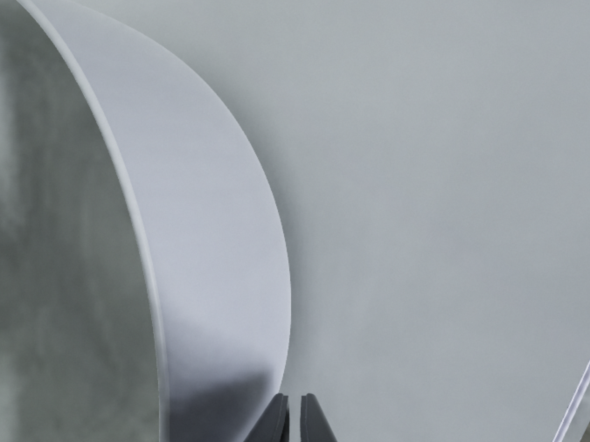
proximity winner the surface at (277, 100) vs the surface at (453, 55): the surface at (453, 55)
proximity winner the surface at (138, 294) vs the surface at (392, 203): the surface at (392, 203)
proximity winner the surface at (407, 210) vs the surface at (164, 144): the surface at (164, 144)
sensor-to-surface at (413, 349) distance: 14.0 centimeters
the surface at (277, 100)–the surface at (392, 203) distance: 4.7 centimeters
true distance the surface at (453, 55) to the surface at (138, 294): 14.3 centimeters
